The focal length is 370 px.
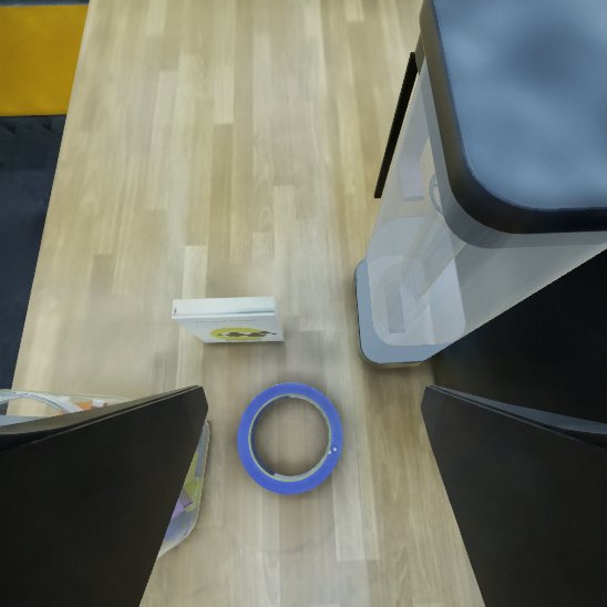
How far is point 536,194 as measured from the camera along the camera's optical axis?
0.11 meters

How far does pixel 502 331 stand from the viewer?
0.802 ft

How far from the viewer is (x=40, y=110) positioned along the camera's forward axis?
1.50 m

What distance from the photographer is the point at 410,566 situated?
1.096ft

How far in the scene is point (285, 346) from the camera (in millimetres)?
407

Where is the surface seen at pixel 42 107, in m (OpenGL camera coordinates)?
(-1.022, 0.767, -1.500)

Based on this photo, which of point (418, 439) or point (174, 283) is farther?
point (174, 283)

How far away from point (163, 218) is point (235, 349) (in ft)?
0.63

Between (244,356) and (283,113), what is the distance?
0.34 meters

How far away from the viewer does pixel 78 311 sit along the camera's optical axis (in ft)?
1.40

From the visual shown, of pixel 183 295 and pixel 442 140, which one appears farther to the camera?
pixel 183 295

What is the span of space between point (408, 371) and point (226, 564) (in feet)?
0.85

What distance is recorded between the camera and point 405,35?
1.832ft

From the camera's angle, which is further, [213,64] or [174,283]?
[213,64]

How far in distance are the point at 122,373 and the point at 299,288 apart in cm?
21.5

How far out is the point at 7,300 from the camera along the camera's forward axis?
1.24m

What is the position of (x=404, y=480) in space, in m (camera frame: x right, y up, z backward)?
(0.102, -0.178, -0.358)

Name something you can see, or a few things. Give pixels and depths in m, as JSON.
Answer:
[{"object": "blue tape roll", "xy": [327, 408], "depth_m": 0.360}, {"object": "small white book", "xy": [213, 316], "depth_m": 0.316}]
